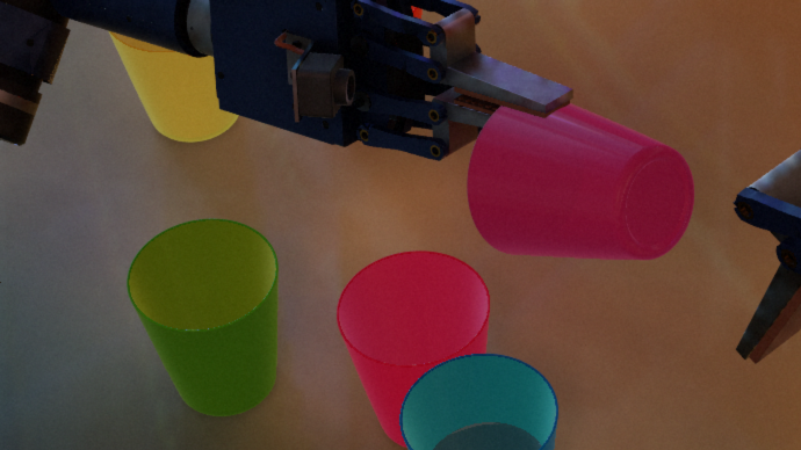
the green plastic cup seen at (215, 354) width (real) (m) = 0.07
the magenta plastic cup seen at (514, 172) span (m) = 0.10
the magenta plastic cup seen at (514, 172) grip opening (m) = 0.07
